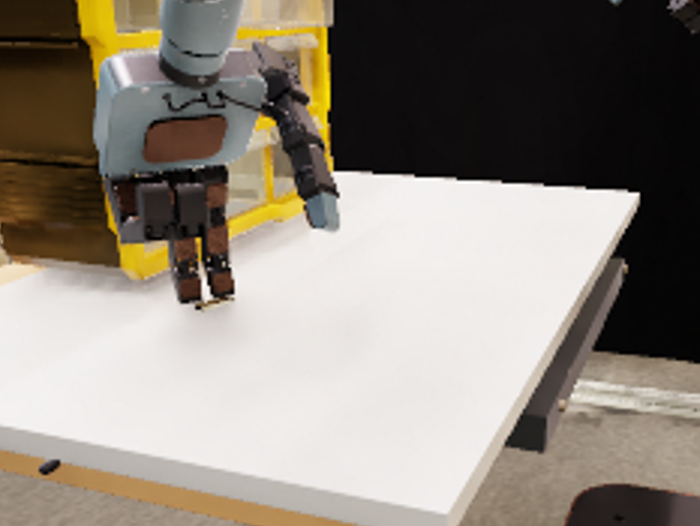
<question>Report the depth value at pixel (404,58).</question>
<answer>Approximately 2.1 m.</answer>
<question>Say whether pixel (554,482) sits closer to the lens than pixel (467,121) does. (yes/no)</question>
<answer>yes</answer>
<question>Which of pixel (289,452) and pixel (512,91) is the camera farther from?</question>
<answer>Pixel (512,91) is more distant.</answer>
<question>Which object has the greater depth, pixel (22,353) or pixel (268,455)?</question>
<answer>Pixel (22,353), by depth.</answer>
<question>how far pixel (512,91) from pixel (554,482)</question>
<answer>About 0.9 m.</answer>
